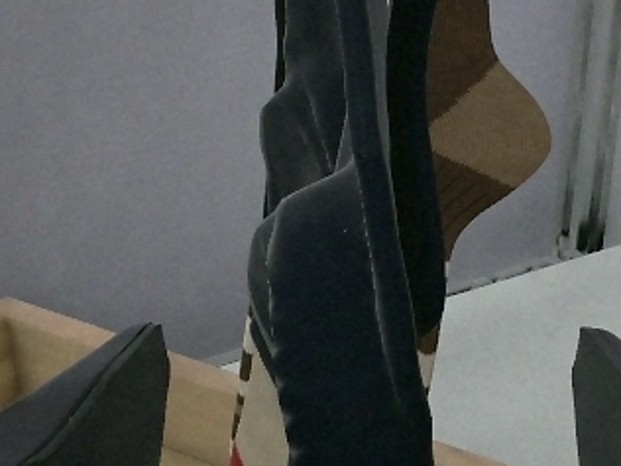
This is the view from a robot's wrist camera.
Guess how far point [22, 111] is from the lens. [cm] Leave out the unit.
60.1

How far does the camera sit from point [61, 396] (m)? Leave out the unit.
0.115

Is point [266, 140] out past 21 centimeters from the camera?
yes

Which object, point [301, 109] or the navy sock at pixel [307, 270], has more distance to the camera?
point [301, 109]

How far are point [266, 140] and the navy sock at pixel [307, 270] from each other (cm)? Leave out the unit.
12.5

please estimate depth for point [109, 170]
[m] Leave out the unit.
0.639

